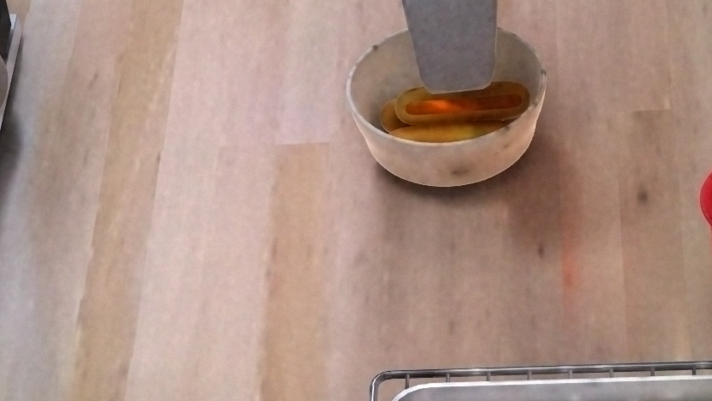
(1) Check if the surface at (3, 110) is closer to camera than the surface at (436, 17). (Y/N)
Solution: N
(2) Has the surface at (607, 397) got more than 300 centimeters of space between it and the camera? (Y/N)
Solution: N
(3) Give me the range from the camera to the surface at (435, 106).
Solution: 153 centimeters
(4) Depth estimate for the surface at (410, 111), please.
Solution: 153 centimeters
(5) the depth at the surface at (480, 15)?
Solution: 138 centimeters
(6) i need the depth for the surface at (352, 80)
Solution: 154 centimeters
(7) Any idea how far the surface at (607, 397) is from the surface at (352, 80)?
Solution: 36 centimeters
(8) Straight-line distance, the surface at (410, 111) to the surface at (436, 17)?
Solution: 15 centimeters
